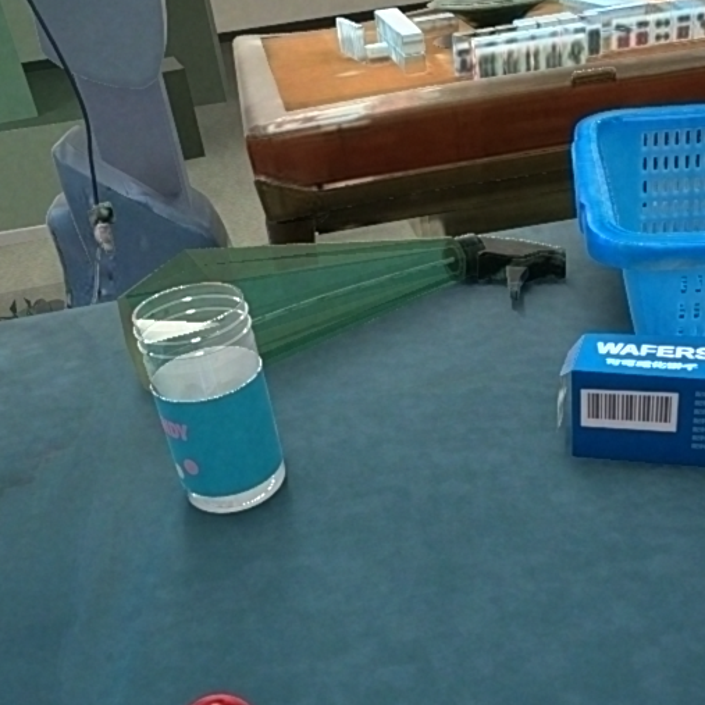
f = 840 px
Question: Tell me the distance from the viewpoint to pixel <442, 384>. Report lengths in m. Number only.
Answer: 0.520

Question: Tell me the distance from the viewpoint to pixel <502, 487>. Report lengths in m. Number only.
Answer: 0.422

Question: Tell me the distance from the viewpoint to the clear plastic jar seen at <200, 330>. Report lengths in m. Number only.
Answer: 0.388

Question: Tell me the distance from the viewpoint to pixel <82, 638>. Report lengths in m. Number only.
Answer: 0.373

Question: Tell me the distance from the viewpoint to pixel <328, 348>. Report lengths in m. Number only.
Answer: 0.585

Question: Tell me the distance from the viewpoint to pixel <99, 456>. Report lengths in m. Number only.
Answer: 0.505

